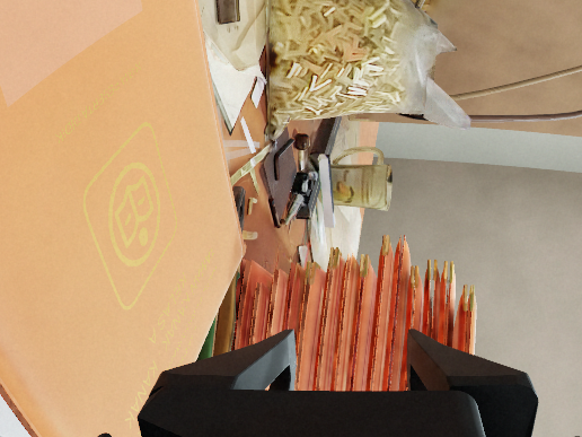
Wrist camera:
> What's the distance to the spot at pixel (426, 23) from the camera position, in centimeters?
54.8 centimeters.
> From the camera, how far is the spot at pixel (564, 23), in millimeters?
760 millimeters.
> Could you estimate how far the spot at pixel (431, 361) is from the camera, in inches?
5.3 inches.
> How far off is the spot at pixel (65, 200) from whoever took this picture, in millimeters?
218 millimeters.
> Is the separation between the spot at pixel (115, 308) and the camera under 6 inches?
No.
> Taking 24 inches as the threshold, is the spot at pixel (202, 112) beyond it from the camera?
No.
